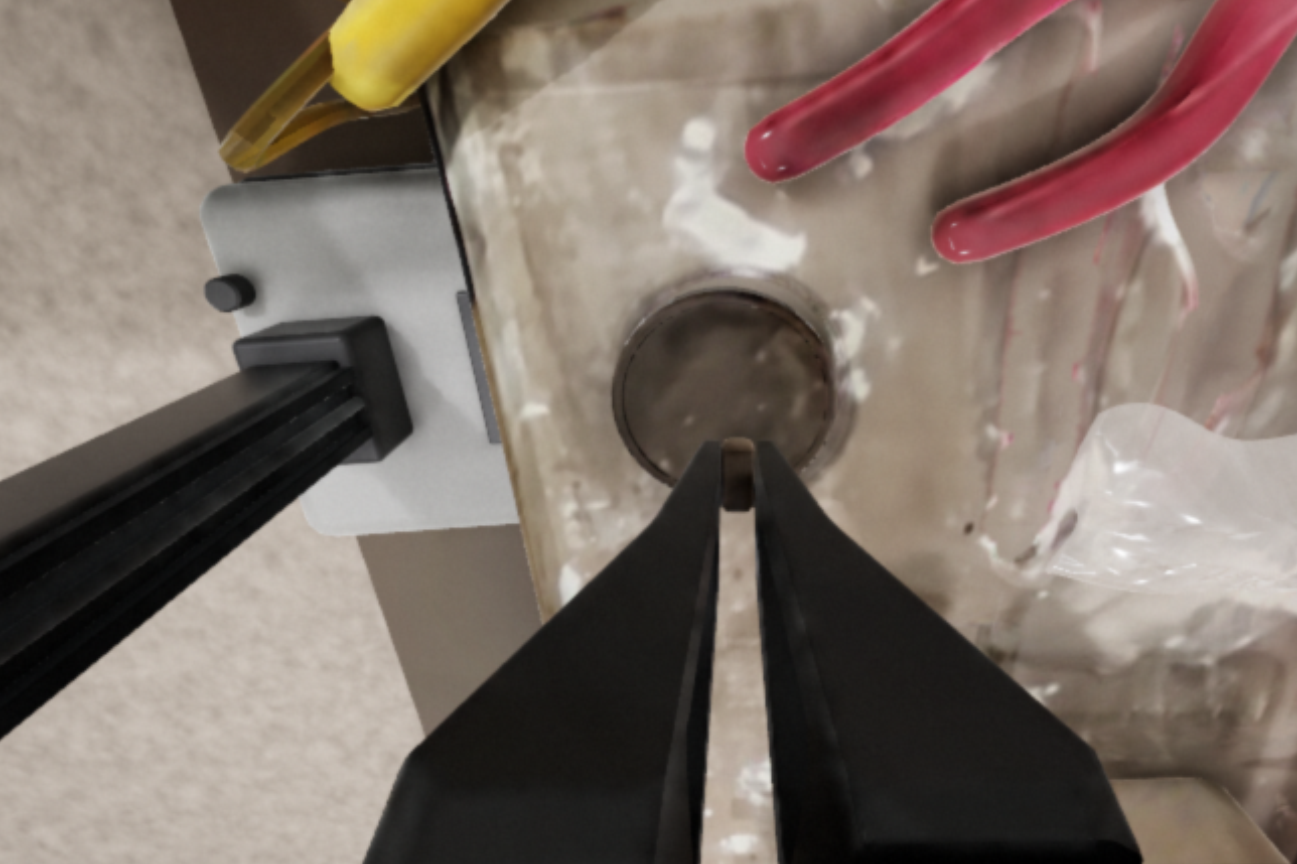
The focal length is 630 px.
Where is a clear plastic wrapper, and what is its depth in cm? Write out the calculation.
Position in the image: (1237, 500)
Edges: (1217, 591), (1230, 439)
Size in pixels = √((1230 - 1217)² + (591 - 439)²) = 153 px
Actual size ≈ 3.8 cm
Depth = focal length · actual size / size in pixels = 630 · 3.8 / 153 = 15.6 cm
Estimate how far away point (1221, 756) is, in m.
0.203
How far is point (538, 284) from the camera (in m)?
0.146
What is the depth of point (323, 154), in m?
0.868
